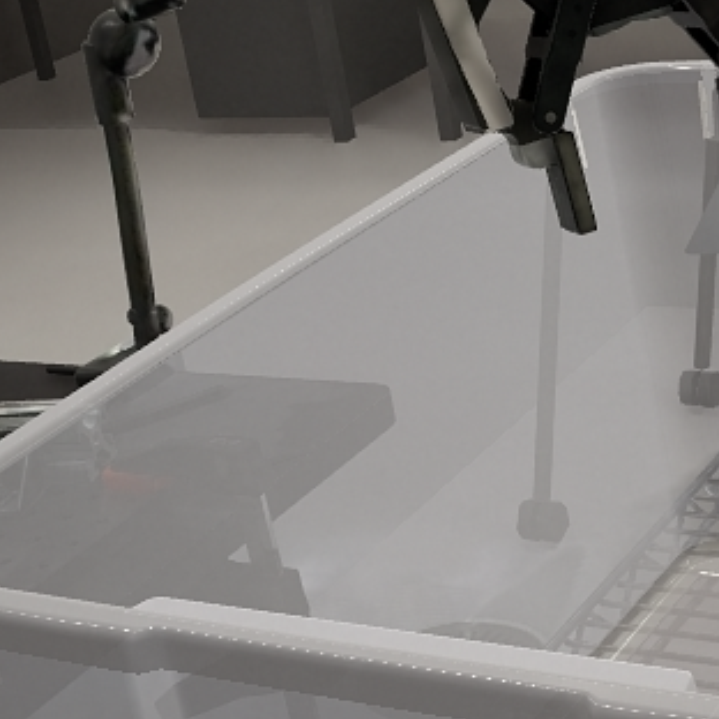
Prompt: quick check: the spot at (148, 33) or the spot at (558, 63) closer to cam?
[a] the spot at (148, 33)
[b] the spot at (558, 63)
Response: b

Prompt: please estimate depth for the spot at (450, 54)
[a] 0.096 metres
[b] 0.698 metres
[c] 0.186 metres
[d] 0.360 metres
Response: b

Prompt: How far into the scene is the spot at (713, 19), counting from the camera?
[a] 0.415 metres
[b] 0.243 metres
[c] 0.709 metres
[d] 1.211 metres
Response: c

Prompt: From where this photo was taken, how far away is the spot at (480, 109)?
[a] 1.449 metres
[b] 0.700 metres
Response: b

